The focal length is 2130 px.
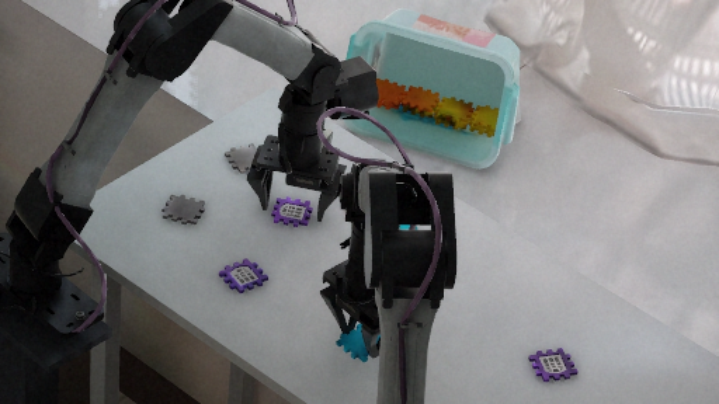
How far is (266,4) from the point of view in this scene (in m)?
3.39

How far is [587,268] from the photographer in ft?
9.72

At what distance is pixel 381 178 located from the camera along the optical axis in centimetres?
224.7

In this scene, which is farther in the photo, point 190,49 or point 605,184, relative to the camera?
point 605,184

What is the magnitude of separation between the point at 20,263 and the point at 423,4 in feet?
3.42

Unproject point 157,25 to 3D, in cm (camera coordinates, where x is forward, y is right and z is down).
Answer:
(251.5, -23.8, -20.9)

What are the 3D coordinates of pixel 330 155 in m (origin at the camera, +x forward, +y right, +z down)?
(2.828, -0.038, -0.063)

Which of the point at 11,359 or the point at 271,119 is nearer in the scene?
the point at 11,359

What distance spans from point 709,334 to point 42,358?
90.3 cm

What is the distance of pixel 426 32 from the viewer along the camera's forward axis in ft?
10.01

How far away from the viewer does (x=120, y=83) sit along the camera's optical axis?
2535 mm

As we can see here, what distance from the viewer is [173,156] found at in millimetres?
2956

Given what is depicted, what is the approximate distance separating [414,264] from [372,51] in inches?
38.52

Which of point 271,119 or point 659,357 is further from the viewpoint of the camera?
point 271,119

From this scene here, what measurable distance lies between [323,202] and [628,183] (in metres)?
0.53

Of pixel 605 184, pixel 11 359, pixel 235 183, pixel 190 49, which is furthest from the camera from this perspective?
pixel 605 184

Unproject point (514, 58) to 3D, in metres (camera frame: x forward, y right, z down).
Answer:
(3.105, 0.227, -0.210)

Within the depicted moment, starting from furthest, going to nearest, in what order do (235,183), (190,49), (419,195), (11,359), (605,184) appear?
1. (605,184)
2. (235,183)
3. (11,359)
4. (190,49)
5. (419,195)

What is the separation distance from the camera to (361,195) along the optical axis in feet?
7.98

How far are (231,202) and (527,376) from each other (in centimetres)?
49.2

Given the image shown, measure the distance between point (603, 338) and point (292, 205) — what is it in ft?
1.52

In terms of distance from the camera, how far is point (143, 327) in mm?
3519

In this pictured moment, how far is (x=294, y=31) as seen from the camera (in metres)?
2.66
